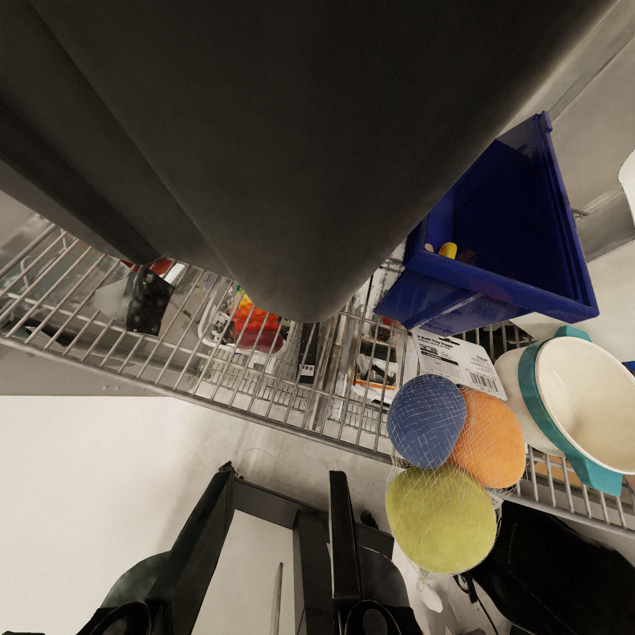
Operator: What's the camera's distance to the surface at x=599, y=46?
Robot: 56.4 cm from the camera.
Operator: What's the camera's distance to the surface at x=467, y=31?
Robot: 3.6 cm from the camera.
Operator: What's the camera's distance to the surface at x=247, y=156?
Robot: 6.7 cm from the camera.
